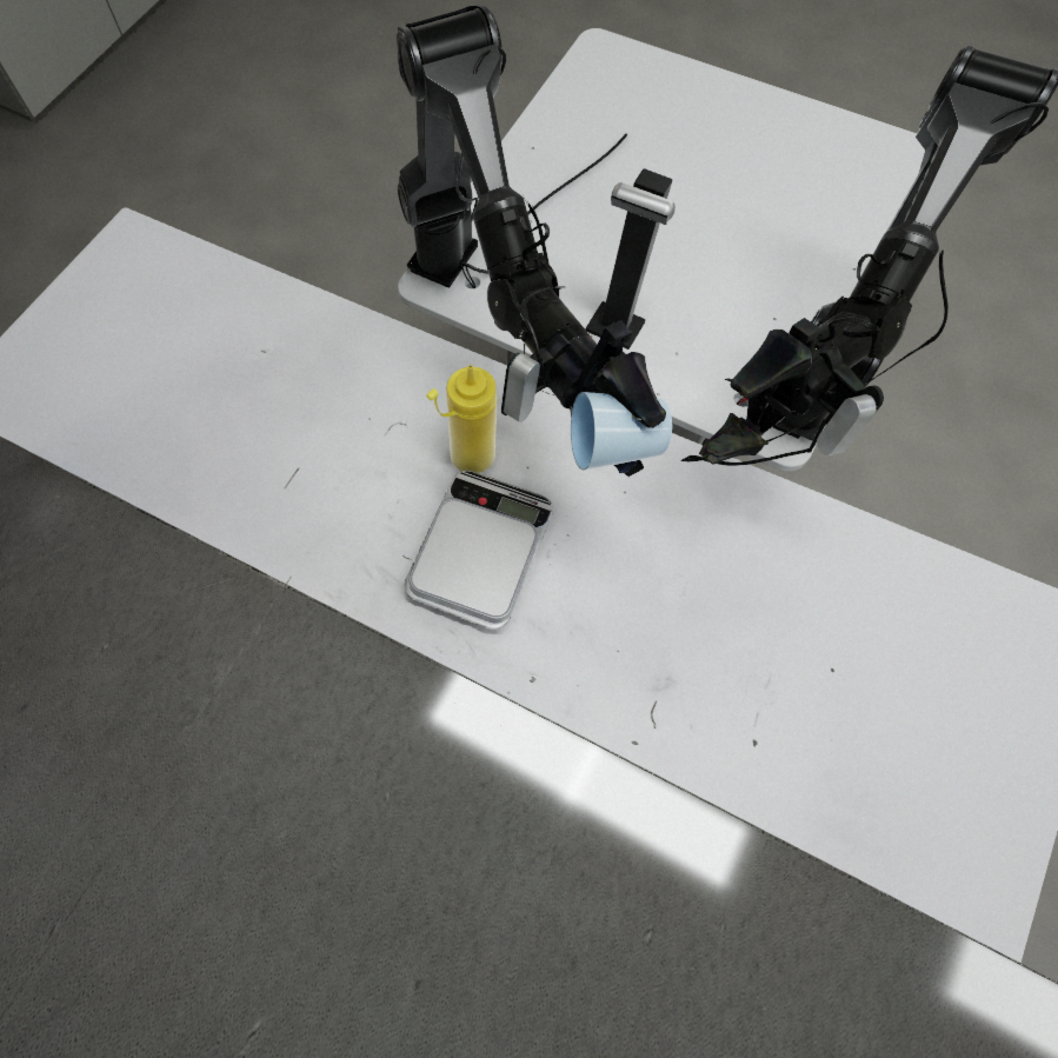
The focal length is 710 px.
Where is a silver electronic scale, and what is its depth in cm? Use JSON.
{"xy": [479, 508], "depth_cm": 95.6}
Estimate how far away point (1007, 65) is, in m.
0.710
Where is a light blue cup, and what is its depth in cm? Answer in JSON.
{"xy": [609, 437], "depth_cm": 66.8}
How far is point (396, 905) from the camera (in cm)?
73.6
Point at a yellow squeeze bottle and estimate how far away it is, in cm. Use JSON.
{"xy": [464, 439], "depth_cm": 93.2}
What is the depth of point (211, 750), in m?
0.797
